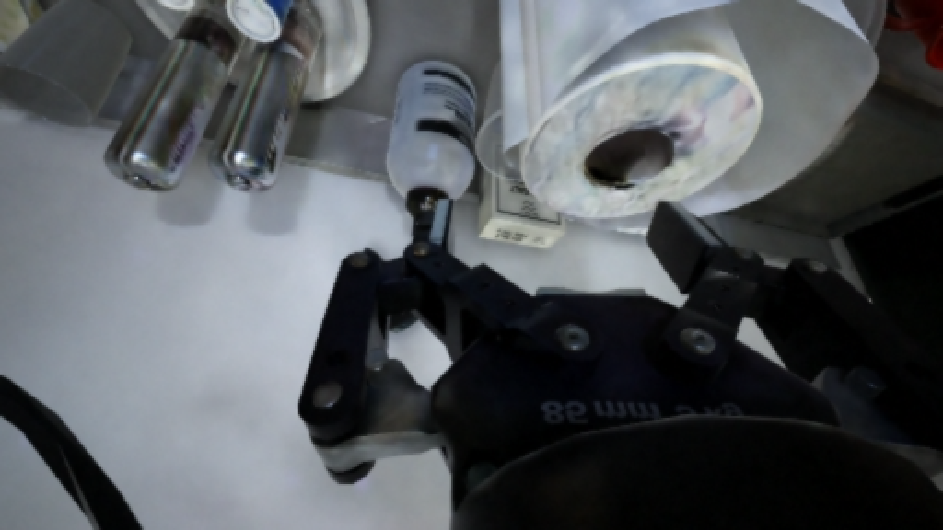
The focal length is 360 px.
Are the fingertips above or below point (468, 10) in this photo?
In the photo, the fingertips are below point (468, 10).
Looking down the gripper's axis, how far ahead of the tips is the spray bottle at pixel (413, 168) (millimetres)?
Estimated 210 mm.
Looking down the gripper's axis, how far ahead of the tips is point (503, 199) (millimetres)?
Estimated 248 mm.
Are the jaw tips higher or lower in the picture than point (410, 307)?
The jaw tips are higher in the picture.
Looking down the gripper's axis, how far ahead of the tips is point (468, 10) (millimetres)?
Estimated 311 mm.
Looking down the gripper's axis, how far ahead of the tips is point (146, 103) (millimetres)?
Estimated 163 mm.
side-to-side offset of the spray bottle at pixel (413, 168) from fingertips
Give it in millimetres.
Something like 101 mm left.
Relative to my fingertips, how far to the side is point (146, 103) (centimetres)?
30.9 cm left.
